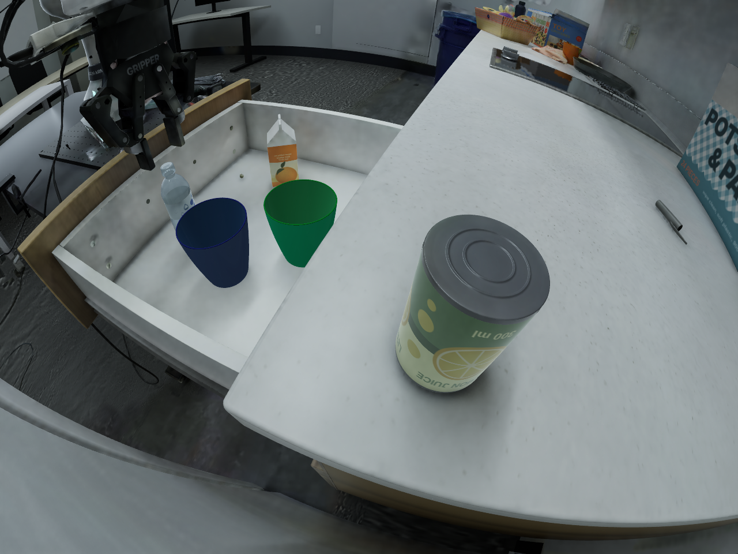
Could you tell me how far apart the blue cup located at [217, 229] and the basket located at [492, 19] really are? Tell me briefly. -> Close to 1348 millimetres.
What's the distance to the basket located at [492, 19] from the camera position? Tell me briefly. -> I'd say 966 millimetres.
Has the small clear bottle located at [181, 190] got more than 220 millimetres of space between it and the camera? True or false? -> True
How much distance separates the camera from pixel [332, 538]? Tell me briefly. -> Pixel [332, 538] sits about 327 millimetres away.
Let me know the depth of the blue cup located at [217, 229]. Tell me briefly. -> Its depth is about 348 millimetres.
Depth-wise, pixel [262, 445] or pixel [655, 498]: which comes first? Tell me briefly. -> Pixel [655, 498], I think.
